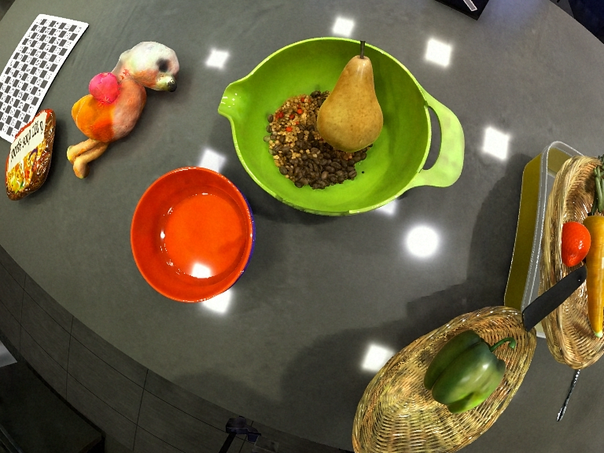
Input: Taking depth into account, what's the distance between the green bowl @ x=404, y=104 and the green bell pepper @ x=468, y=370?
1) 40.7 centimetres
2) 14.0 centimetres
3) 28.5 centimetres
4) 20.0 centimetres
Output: 3) 28.5 centimetres
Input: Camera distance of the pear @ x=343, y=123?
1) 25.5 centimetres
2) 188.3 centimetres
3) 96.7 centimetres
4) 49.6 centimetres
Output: 1) 25.5 centimetres
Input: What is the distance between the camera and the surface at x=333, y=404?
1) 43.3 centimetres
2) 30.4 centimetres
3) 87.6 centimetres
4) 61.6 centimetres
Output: 2) 30.4 centimetres
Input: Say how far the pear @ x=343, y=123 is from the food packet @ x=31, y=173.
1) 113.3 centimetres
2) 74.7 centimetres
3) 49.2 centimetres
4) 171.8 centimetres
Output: 3) 49.2 centimetres
